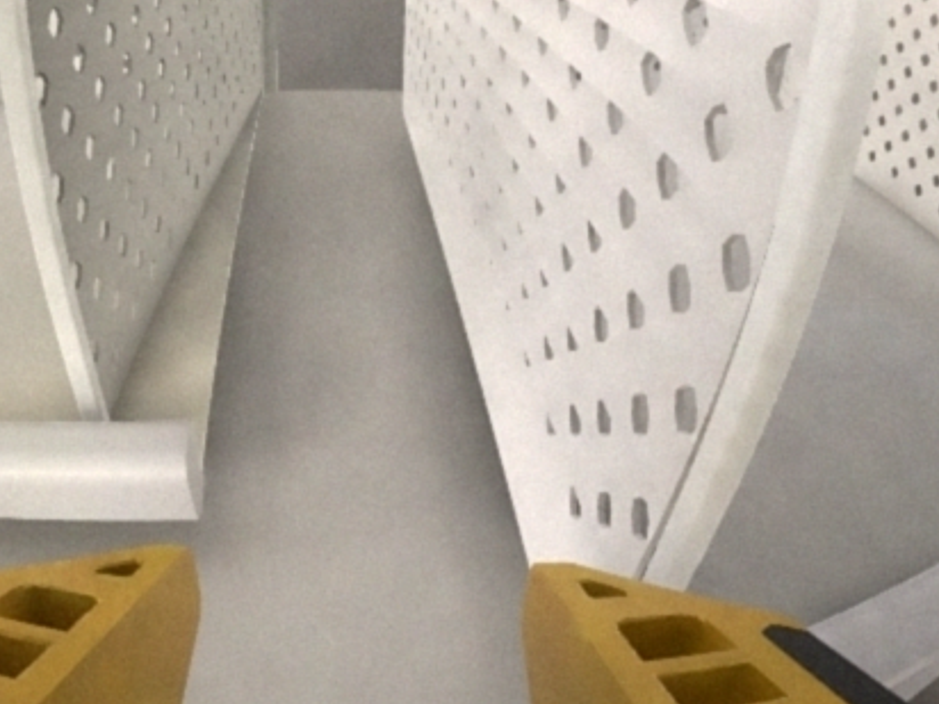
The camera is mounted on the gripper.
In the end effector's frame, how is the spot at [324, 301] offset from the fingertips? left: 2.6 cm, then down: 4.2 cm, then forward: 21.3 cm
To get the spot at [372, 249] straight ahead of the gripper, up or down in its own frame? down
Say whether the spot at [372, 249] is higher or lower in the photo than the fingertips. higher
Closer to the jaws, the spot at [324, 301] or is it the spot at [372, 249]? the spot at [324, 301]
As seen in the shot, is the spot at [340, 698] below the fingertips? yes
